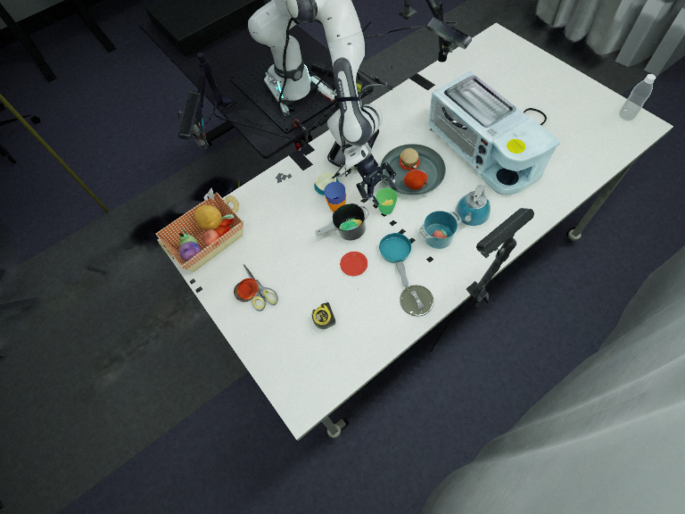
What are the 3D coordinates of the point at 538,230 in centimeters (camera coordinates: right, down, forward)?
(69.3, -9.3, 156.8)

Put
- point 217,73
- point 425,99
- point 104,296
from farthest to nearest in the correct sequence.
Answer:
point 104,296
point 217,73
point 425,99

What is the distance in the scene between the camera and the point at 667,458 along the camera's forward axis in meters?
0.400

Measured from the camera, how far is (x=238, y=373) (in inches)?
86.83

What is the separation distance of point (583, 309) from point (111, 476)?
239.0 centimetres

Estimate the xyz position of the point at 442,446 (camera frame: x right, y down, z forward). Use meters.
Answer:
(0.447, 0.845, 1.973)

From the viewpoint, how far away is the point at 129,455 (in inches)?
81.20

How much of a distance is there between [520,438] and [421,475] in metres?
0.672

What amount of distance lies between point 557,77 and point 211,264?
1.647 metres

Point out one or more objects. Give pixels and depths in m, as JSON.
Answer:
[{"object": "green cup", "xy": [391, 194], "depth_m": 1.631}, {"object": "glass lid", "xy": [413, 301], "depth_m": 1.467}, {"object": "bottle", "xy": [644, 90], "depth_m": 1.645}, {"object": "teal kettle", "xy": [467, 214], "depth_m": 1.558}, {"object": "black pot", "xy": [354, 211], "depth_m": 1.619}, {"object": "red plate", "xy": [348, 267], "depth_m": 1.558}]

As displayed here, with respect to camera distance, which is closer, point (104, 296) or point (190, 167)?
point (104, 296)

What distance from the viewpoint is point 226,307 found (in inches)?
60.03

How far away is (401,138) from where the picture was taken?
1822 millimetres

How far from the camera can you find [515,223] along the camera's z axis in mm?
1118

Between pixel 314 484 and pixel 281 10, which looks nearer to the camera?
pixel 281 10

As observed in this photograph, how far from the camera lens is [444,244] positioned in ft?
5.019

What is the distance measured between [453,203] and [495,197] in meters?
0.157

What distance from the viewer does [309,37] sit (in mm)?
2136
